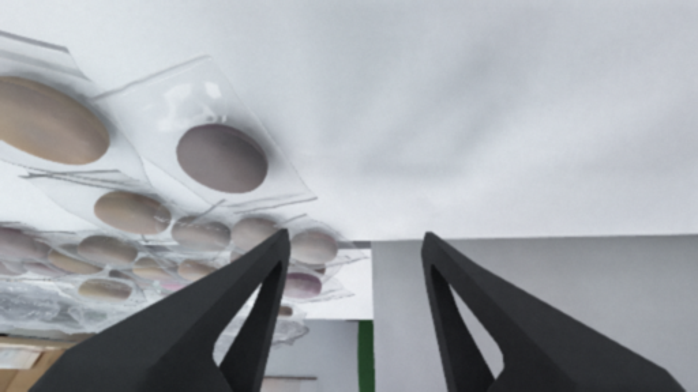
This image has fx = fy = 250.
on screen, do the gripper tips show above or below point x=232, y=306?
Above
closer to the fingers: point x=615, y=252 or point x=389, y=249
Point x=389, y=249
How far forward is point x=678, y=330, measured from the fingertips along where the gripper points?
Roughly 7 millimeters
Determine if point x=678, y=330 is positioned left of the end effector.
No
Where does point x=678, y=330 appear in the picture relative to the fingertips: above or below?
Below
